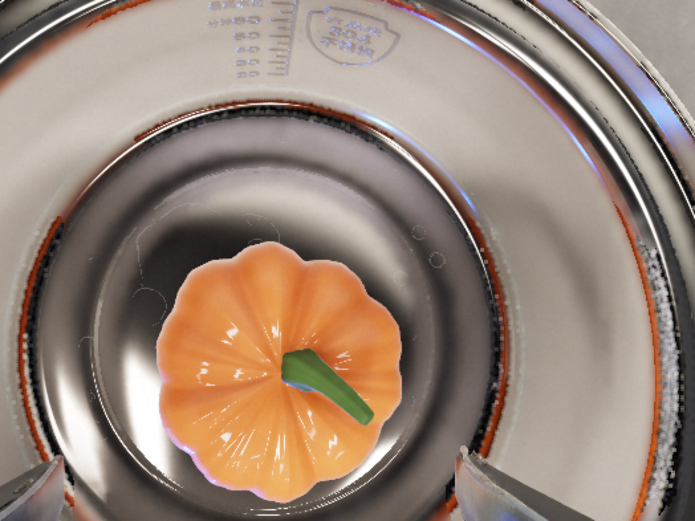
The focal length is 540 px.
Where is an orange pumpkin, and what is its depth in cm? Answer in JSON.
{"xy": [265, 408], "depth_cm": 15.1}
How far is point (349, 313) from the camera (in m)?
0.158
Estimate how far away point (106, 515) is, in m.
0.200
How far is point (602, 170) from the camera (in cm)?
14.4
